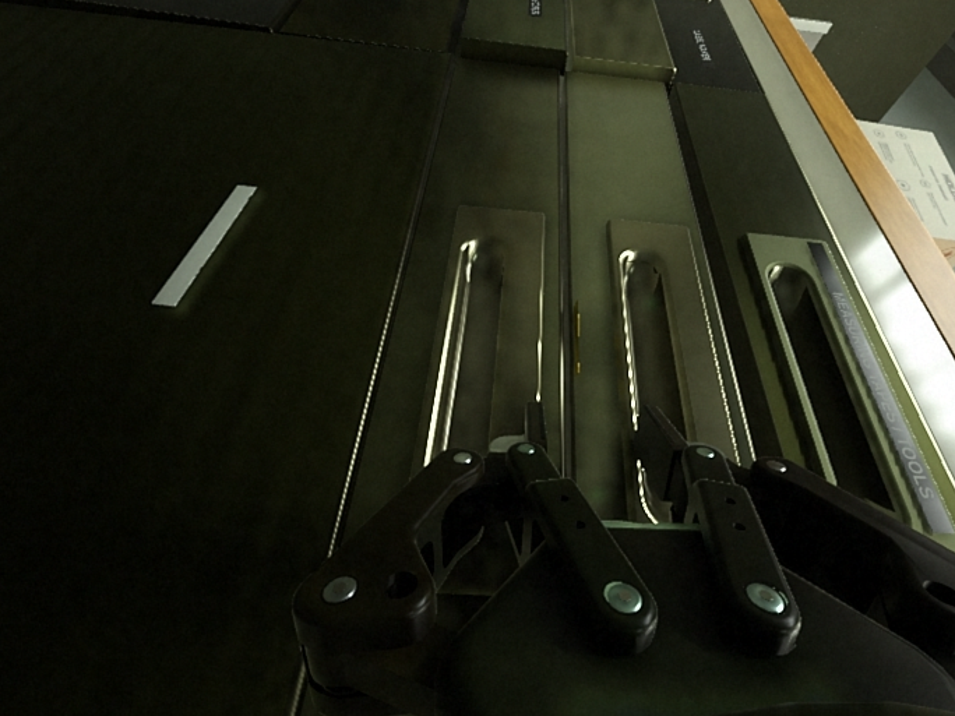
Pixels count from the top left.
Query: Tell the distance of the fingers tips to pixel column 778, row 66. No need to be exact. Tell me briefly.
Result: Distance from the fingertips to pixel column 778, row 66: 43 centimeters.
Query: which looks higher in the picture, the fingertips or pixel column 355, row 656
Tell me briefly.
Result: The fingertips are higher in the picture.
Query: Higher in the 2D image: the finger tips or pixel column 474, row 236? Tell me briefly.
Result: Pixel column 474, row 236 is higher in the 2D image.
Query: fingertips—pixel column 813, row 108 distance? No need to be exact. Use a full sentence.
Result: The gap from the gripper tips to pixel column 813, row 108 is around 37 centimeters.
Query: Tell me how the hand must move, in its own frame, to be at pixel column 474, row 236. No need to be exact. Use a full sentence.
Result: The hand-frame displacement from the fingertips to pixel column 474, row 236 is 5 centimeters left, 7 centimeters up and 9 centimeters forward.
